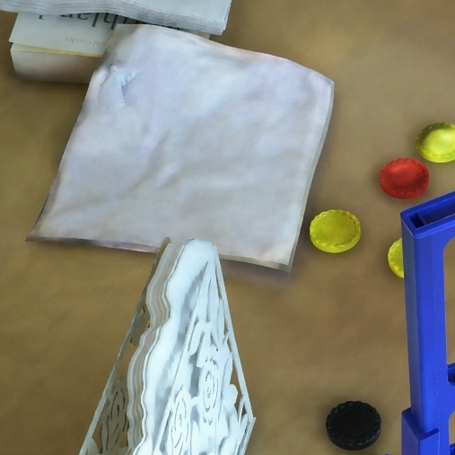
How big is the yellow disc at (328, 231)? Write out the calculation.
True span ~ 3.1 cm
Endpoints: (309, 231), (360, 231)
Span in pixels = 360 - 309 = 51 px
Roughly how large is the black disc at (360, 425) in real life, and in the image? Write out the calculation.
True span ~ 3.1 cm
Endpoints: (325, 425), (381, 425)
Span in pixels = 381 - 325 = 56 px
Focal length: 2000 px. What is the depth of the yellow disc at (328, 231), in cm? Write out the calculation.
Depth = focal length * true span / span in pixels = 2000 * 3.1 / 51 = 121.6 cm
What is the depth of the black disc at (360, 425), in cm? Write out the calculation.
Depth = focal length * true span / span in pixels = 2000 * 3.1 / 56 = 110.7 cm
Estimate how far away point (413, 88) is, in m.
1.314
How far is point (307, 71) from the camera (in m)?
1.318
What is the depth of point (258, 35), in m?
1.363
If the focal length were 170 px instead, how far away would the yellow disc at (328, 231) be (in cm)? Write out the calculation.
Depth = focal length * true span / span in pixels = 170 * 3.1 / 51 = 10.3 cm
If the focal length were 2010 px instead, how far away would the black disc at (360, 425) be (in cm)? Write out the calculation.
Depth = focal length * true span / span in pixels = 2010 * 3.1 / 56 = 111.3 cm
